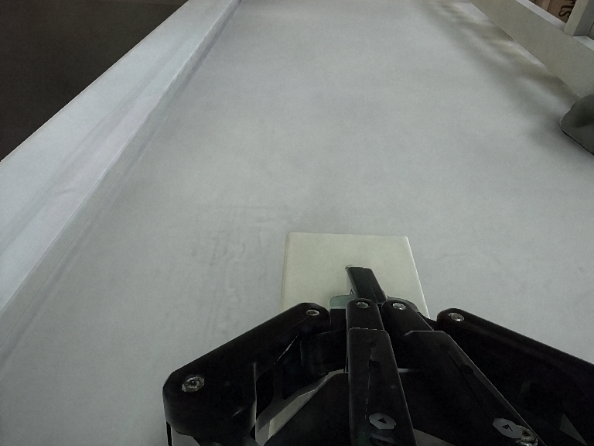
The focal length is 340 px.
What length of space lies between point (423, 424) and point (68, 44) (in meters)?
1.555

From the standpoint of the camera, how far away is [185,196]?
247 millimetres

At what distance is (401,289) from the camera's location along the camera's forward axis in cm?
18.7

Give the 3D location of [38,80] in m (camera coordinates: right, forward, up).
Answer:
(-0.980, 1.295, 0.540)

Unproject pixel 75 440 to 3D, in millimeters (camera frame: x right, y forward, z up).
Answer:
(-88, 136, -87)

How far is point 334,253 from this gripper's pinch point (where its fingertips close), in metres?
0.039

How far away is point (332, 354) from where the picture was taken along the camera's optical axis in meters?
0.119

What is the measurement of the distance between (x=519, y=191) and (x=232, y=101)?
28.0 cm

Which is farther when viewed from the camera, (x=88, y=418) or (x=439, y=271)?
(x=439, y=271)

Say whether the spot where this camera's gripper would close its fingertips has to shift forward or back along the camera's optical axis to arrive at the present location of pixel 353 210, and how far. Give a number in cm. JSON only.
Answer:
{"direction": "forward", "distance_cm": 7.1}

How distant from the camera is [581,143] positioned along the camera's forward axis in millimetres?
319

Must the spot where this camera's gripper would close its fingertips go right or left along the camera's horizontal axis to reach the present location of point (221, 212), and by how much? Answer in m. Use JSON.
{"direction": "left", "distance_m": 0.082}

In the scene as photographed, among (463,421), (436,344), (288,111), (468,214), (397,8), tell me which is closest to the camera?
(463,421)

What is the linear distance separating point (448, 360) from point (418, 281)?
0.352ft

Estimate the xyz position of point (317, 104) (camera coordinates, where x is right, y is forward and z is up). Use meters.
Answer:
(0.022, 0.364, 0.126)

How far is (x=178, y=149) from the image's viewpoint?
0.290 metres

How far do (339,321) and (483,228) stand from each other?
0.162 metres

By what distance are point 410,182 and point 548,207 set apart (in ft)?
0.333

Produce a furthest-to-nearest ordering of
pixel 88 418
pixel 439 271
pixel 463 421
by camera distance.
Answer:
pixel 439 271 → pixel 88 418 → pixel 463 421

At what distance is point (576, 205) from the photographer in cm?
25.8

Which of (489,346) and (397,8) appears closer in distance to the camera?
(489,346)

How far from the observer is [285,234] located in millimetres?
224

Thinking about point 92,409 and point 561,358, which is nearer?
point 561,358

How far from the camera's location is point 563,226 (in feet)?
0.788

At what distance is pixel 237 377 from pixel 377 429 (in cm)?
3.6

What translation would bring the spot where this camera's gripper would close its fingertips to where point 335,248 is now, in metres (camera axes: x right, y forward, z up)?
(-0.006, 0.037, 0.019)

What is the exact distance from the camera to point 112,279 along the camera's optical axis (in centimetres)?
19.2
